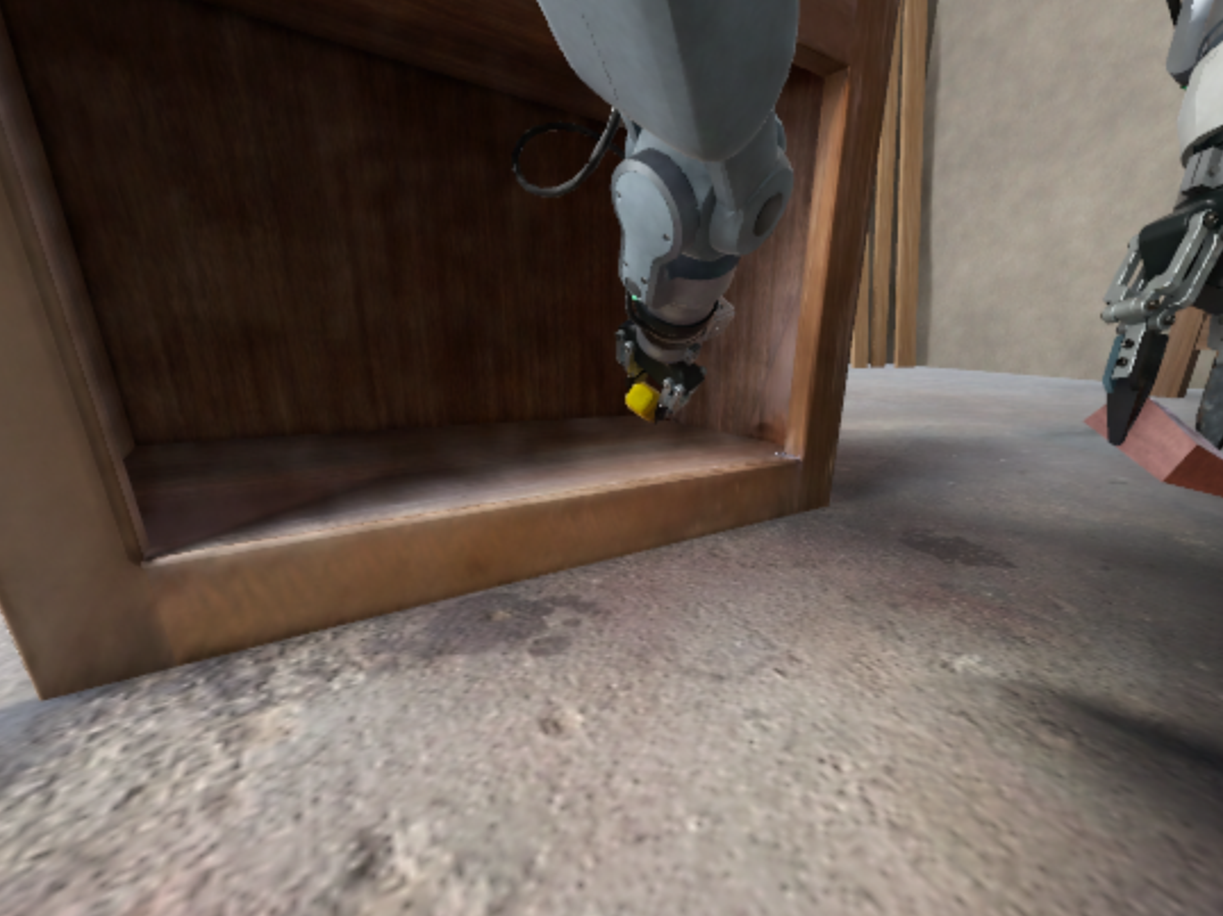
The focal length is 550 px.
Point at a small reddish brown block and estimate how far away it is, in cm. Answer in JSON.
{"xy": [1153, 446], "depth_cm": 28.9}
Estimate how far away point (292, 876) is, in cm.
20.2
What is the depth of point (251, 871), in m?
0.203
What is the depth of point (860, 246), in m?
0.554
